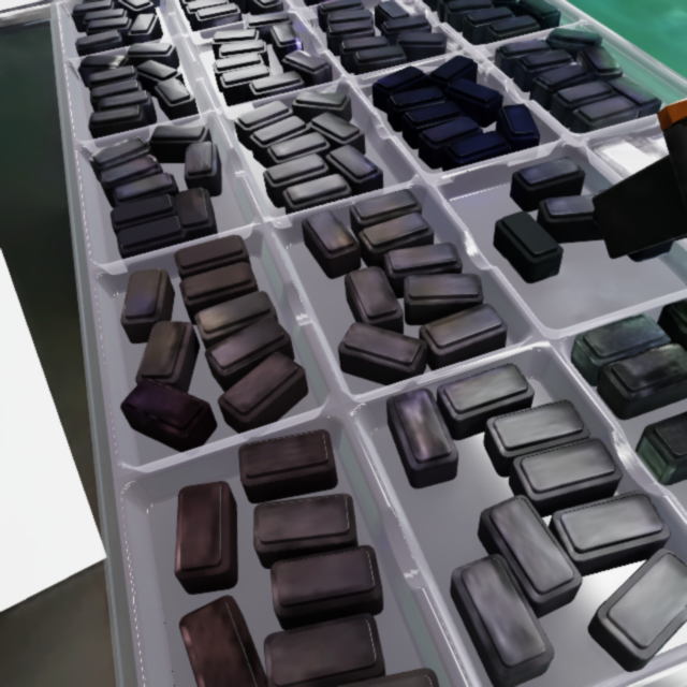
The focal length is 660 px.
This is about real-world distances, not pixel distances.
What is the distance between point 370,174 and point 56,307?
0.14 m

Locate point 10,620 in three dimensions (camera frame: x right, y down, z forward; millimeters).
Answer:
(-90, 75, 179)

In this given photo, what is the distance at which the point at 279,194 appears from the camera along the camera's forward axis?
28.2 cm

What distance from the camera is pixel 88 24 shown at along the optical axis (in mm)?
411

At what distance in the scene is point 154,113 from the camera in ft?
1.12

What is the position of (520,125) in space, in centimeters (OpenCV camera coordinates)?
(7.8, -9.6, 29.2)

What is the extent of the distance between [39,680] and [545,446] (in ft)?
0.48

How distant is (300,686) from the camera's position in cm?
15.0

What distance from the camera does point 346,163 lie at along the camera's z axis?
11.14 inches

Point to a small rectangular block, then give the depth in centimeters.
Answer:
[535,258], 23.7 centimeters

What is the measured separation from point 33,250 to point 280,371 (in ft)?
0.48

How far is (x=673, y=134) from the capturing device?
0.14m

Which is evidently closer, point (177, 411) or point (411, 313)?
point (177, 411)

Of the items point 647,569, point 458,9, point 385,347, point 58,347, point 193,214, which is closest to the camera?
point 647,569

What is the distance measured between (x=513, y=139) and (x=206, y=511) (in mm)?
207

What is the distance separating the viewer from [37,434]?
21.7cm

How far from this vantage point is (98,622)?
0.18 metres

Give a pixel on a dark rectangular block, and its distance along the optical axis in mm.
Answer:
(503,611), 155 mm

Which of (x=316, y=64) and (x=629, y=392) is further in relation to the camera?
(x=316, y=64)
